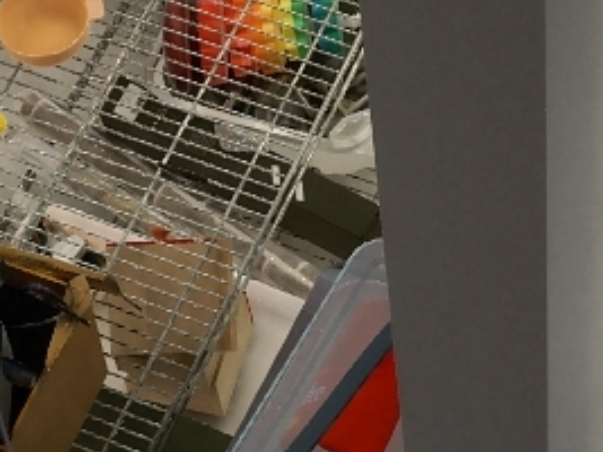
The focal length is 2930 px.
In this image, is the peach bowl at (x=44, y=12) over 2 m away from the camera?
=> Yes
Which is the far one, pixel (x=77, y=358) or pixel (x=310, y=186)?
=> Pixel (x=310, y=186)
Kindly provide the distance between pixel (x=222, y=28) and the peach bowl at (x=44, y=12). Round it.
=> 0.5 m
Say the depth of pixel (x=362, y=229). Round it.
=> 4.0 m
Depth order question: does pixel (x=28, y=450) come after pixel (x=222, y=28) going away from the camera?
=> No
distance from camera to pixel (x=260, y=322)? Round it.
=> 3.9 m
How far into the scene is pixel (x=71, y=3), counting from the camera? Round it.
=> 3.7 m
